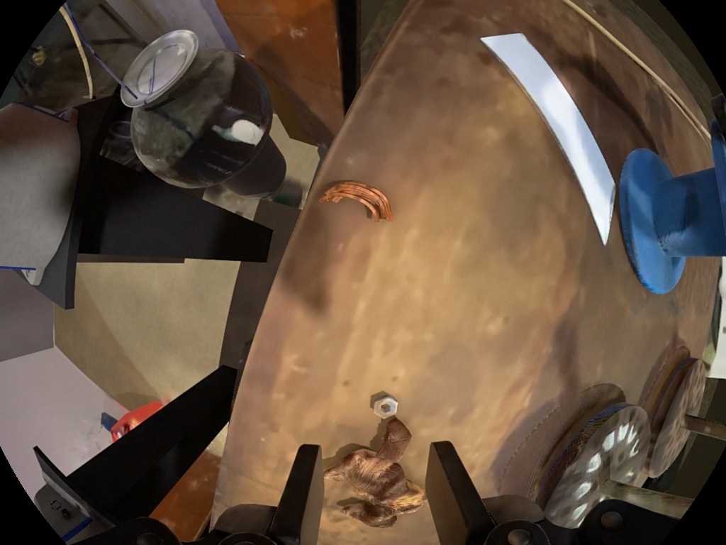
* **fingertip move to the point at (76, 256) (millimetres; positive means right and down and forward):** [-262, -75, 81]
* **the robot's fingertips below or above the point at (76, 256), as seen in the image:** below
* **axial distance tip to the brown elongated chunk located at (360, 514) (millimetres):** 72
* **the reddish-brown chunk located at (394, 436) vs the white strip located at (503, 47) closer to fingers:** reddish-brown chunk
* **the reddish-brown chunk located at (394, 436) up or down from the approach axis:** down
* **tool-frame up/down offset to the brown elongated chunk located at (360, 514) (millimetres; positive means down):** 108
